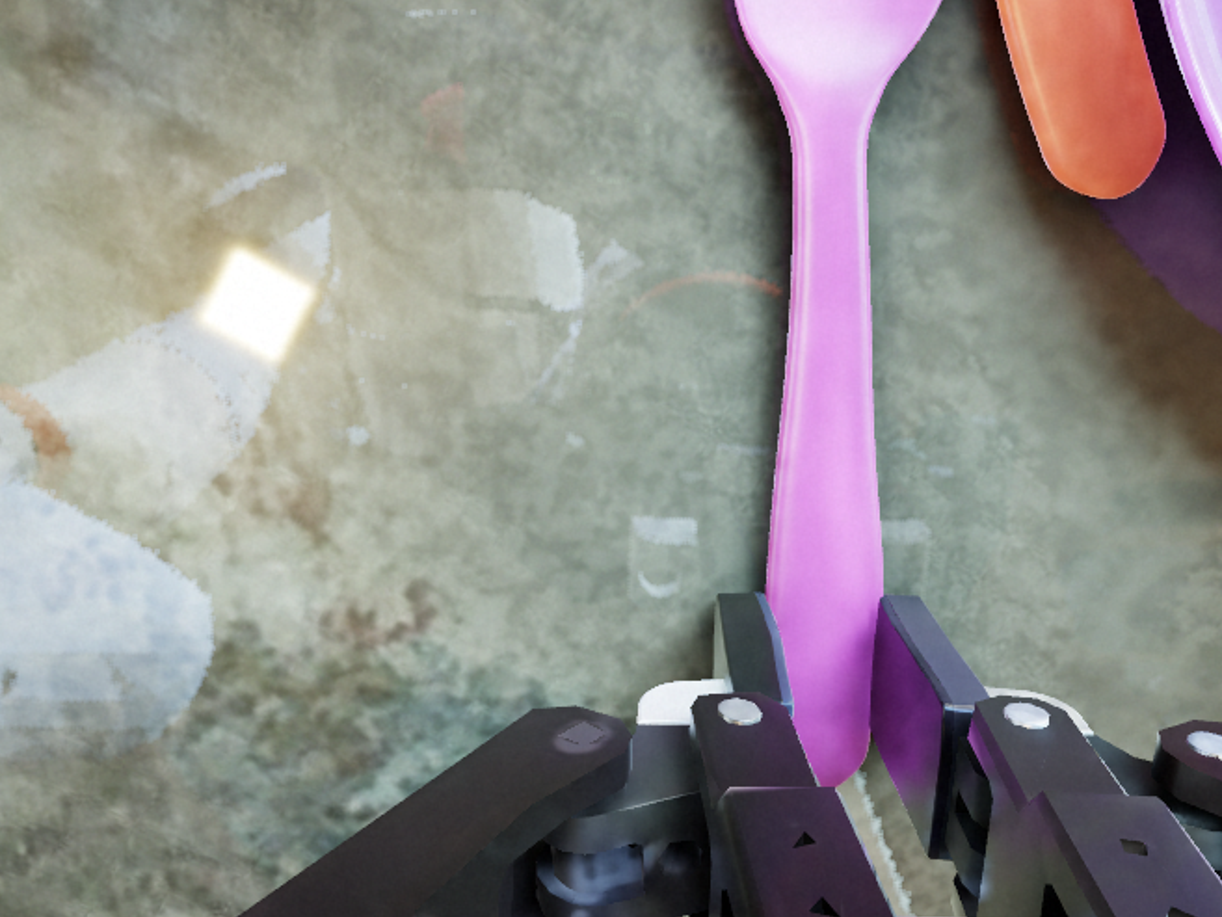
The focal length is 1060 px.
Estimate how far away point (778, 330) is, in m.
0.154
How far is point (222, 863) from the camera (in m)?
0.176
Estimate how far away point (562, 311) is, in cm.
15.3
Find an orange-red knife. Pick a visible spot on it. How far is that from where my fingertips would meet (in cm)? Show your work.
Where the fingertips would meet: at (812, 651), depth ≈ 16.6 cm
Orange-red knife: at (1062, 71), depth ≈ 13.9 cm
Ahead = object depth - fingertip depth = 13.9 - 16.6 = -2.7 cm
Right of the fingertips ≈ 2.8 cm
Down from the fingertips ≈ -8.2 cm
Distance = sqrt(ahead^2 + right^2 + down^2) = sqrt((-2.7)^2 + 2.8^2 + (-8.2)^2) = 9.1 cm
